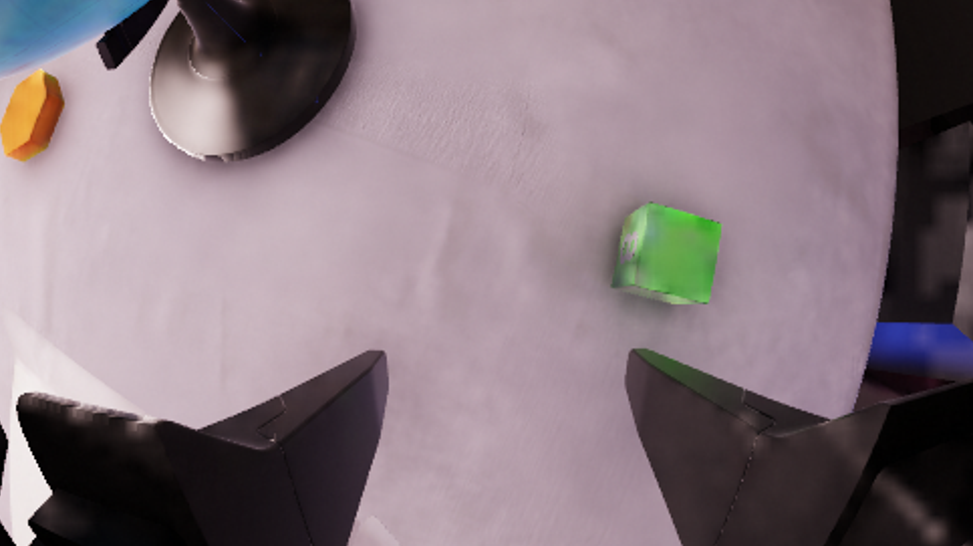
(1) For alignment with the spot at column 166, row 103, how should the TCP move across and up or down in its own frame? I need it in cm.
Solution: left by 14.2, up by 7.9
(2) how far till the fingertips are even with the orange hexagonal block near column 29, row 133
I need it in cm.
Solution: 7.0
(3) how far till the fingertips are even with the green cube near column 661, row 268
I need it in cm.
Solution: 3.2
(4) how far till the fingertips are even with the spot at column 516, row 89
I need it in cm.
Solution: 8.3
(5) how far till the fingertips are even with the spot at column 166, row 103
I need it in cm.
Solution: 7.4
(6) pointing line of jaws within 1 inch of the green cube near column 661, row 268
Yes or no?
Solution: No.
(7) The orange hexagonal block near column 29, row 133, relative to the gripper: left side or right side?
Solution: left
